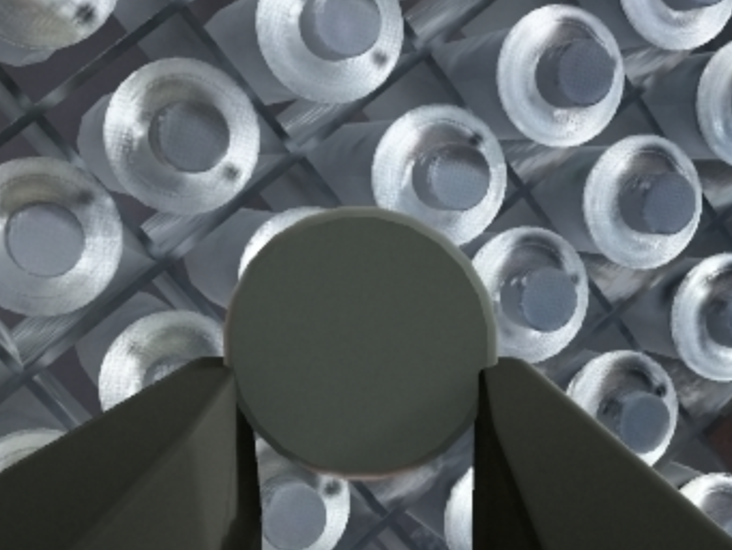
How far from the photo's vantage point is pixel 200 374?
6.7 cm

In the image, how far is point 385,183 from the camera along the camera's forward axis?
28.5 centimetres

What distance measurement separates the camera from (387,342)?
6.8cm

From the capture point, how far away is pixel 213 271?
316 mm

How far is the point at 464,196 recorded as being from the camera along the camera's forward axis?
0.915 ft

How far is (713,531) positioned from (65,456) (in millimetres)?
26

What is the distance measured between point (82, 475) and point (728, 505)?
0.29 meters

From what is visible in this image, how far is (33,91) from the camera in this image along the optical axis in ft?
1.12

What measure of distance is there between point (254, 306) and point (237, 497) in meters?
0.01

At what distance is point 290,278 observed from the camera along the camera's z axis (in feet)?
0.22

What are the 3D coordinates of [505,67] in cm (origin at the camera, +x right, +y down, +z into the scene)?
(3.2, -4.7, 29.2)

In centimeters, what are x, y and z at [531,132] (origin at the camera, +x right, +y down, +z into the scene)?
(3.9, -3.3, 29.5)

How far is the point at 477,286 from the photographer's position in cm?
6.8
